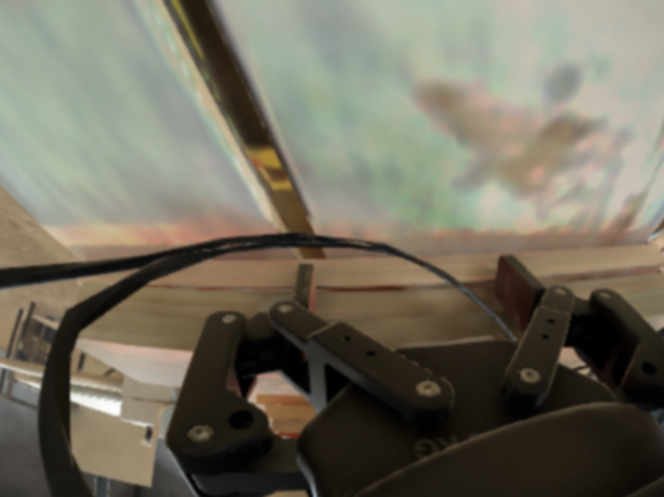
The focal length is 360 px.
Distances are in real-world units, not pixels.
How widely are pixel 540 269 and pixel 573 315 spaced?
0.213 feet

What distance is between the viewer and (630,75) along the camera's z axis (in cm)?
8.2

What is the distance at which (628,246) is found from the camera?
6.73 inches

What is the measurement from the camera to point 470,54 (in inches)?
3.40

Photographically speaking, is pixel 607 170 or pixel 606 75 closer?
pixel 606 75

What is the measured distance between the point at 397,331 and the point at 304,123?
94 millimetres

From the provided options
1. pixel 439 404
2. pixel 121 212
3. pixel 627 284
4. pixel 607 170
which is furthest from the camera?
pixel 627 284

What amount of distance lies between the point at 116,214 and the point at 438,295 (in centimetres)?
15.8

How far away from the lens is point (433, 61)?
0.293 feet

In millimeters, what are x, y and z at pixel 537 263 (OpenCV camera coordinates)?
(109, 9, 169)

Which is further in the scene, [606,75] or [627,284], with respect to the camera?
[627,284]

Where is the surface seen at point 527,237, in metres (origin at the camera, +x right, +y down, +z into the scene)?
(0.099, -0.005, 0.163)

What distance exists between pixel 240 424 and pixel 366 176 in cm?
9.4

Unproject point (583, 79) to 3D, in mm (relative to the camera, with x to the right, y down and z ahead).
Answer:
(82, -55, 88)

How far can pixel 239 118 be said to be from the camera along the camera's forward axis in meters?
0.13

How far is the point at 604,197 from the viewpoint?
0.448 ft

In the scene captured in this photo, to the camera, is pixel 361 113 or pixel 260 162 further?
pixel 260 162

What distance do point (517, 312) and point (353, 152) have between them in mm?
95

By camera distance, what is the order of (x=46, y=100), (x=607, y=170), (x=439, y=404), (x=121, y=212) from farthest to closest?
(x=121, y=212) → (x=607, y=170) → (x=46, y=100) → (x=439, y=404)

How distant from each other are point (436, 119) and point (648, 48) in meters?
0.08

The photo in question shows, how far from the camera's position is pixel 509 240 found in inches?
6.52

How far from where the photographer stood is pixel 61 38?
74mm

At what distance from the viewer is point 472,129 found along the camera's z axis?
0.360 feet
